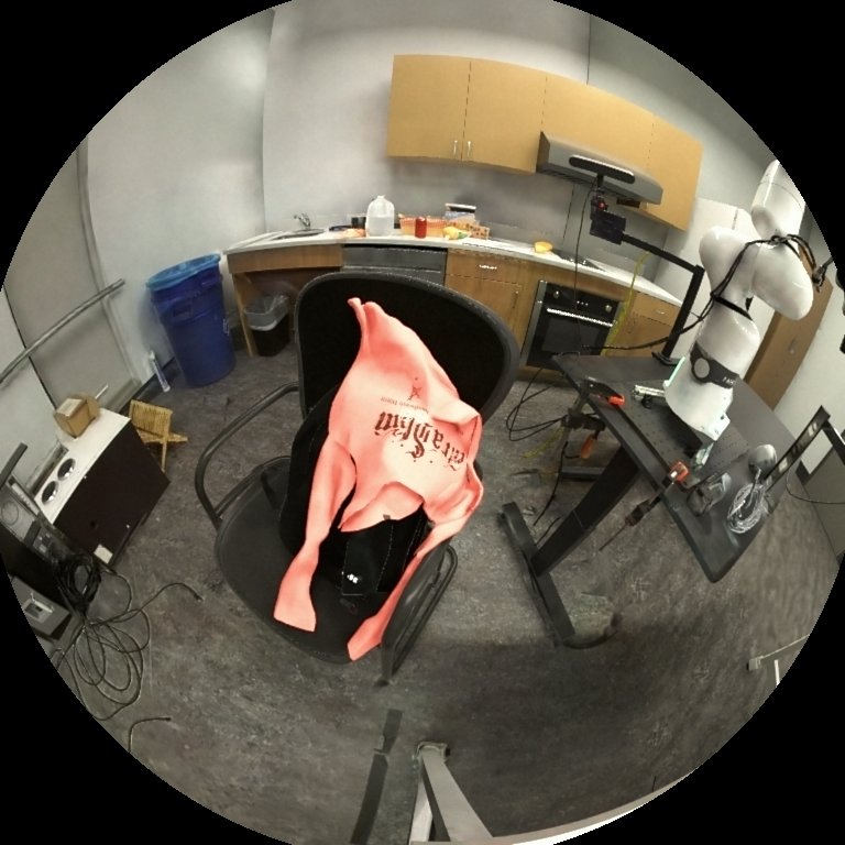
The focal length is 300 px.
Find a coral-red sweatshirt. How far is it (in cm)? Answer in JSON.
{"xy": [409, 402], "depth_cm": 50.5}
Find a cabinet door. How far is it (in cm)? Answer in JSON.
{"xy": [481, 139], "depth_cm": 119.6}
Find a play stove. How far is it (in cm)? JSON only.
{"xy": [85, 492], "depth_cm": 65.2}
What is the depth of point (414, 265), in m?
1.54
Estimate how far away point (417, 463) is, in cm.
45.7
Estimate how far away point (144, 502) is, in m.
1.01
